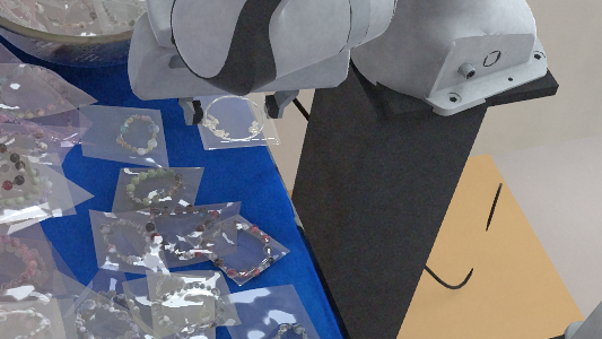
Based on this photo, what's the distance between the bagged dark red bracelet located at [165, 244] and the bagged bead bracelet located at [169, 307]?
~6.5 cm
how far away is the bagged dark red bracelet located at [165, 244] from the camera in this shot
~99.0 cm
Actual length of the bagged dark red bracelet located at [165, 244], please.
~9.9 cm
